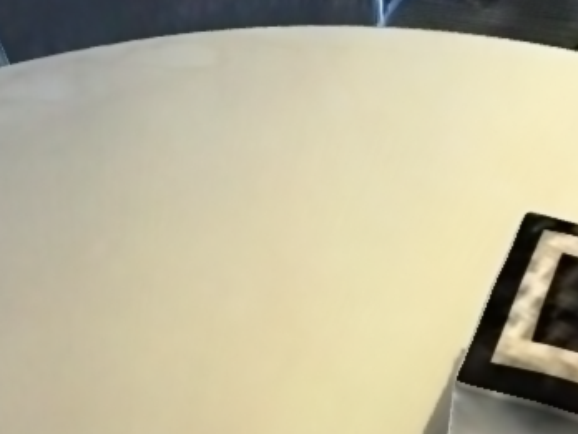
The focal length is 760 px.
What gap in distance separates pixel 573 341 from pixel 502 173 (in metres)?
0.195

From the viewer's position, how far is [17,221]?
0.429m

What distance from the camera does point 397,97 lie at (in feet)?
1.549

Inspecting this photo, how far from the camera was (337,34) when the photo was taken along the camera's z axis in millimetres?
538

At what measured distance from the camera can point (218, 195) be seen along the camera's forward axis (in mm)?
424

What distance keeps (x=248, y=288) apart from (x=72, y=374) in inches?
3.34

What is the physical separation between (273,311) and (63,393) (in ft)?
0.310

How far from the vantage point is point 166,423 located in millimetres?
324

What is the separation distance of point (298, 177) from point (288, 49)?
0.141 m

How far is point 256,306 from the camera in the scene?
1.190 ft

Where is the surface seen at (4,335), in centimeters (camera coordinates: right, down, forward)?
(-12.9, 5.3, 37.1)

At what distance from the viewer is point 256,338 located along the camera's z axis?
349 mm

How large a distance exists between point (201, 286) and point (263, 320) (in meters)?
0.039

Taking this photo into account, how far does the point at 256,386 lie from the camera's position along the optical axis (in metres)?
0.331

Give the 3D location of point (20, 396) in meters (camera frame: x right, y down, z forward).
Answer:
(-0.112, 0.075, 0.345)

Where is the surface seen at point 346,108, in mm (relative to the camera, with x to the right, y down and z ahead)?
(36, -68, 469)

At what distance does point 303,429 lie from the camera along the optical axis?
313 mm

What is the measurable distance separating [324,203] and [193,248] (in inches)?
2.84
